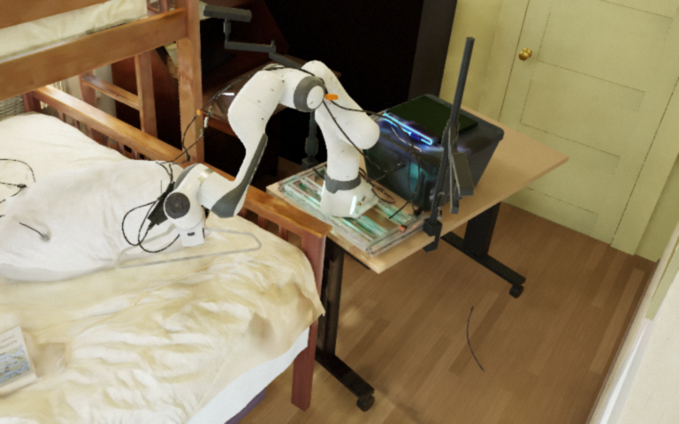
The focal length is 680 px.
What's the depth to the grey coat hanger at (244, 250), in metres? Tell me briefly.
Answer: Looks like 2.09 metres.
How far is pixel (312, 98) away from the grey coat hanger at (244, 250), in metres? Tell me briefly.
Answer: Straight line: 0.52 metres.
Give the depth of pixel (413, 201) relative to the camera. Measure in metres. Tell me briefly.
Answer: Approximately 2.54 metres.
At what distance from the camera does pixel (453, 305) appear, in metres? Tell me briefly.
Answer: Its depth is about 3.31 metres.
